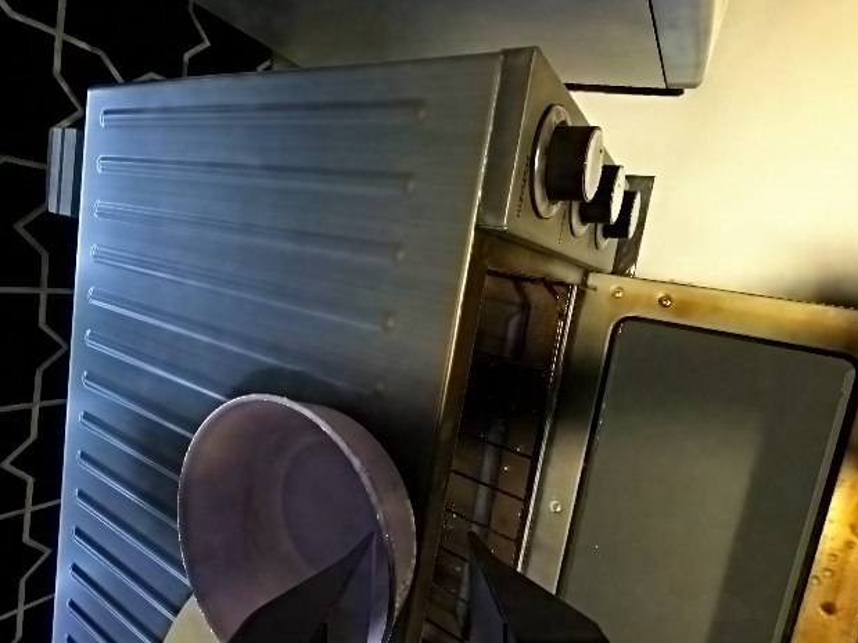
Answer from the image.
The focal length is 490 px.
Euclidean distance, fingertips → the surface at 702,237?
31.9 cm.
